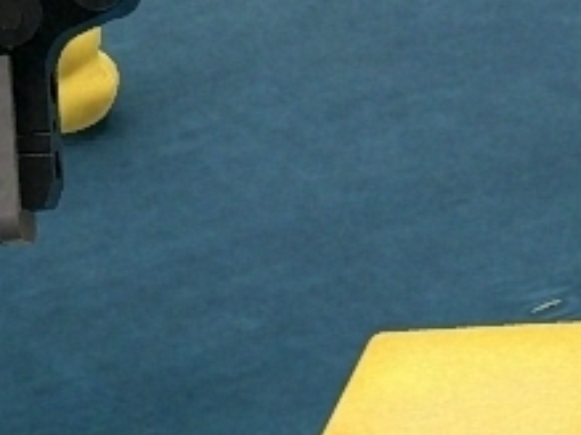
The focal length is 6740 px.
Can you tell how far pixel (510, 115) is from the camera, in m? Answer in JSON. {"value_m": 1.58}
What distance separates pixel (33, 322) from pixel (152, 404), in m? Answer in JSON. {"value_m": 0.06}
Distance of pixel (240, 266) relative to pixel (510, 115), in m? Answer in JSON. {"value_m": 0.10}
